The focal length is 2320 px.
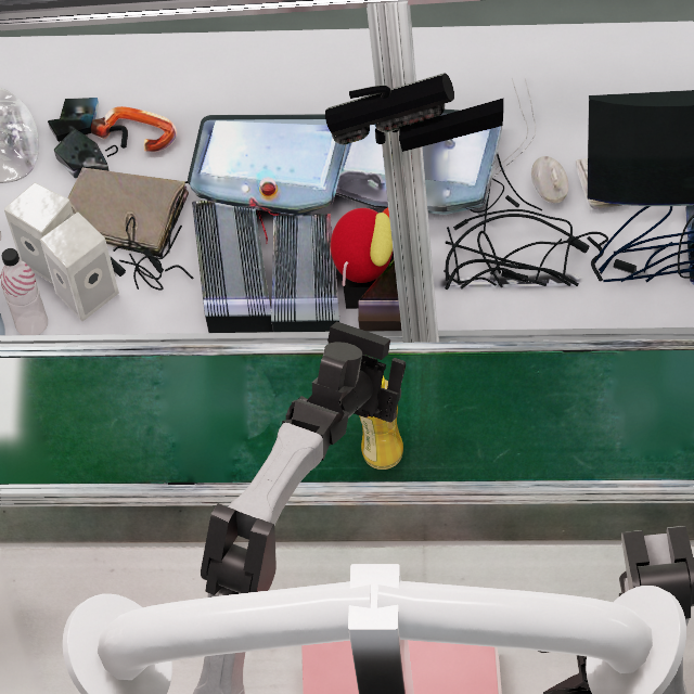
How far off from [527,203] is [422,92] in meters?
1.060

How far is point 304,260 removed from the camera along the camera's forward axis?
4322 mm

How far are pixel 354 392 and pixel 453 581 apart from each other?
549mm

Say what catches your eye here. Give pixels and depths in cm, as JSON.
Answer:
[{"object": "teach pendant", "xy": [265, 175], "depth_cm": 439.8}, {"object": "red plush toy", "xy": [352, 243], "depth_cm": 421.0}, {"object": "black brackets", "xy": [77, 150], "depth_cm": 457.3}, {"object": "carton", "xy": [68, 262], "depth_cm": 423.4}]

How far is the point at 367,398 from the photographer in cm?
351.2

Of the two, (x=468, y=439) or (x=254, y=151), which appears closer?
(x=468, y=439)

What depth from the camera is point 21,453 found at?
385.2 cm

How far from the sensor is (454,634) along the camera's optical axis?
9.272 ft

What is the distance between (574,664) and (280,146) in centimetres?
122.0

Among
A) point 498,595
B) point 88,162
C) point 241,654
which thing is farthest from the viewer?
point 88,162

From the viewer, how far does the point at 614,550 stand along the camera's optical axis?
12.769ft

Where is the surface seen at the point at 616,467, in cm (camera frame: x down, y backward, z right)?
(19.5, -374.8, 43.6)

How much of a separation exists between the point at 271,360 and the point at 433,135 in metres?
0.621

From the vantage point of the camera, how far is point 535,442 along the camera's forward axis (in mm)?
3787

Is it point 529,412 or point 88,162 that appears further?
point 88,162

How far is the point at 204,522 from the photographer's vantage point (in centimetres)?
398.5

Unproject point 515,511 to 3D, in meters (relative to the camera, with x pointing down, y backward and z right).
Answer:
(0.280, -3.950, 0.287)

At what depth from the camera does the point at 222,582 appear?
3.281 metres
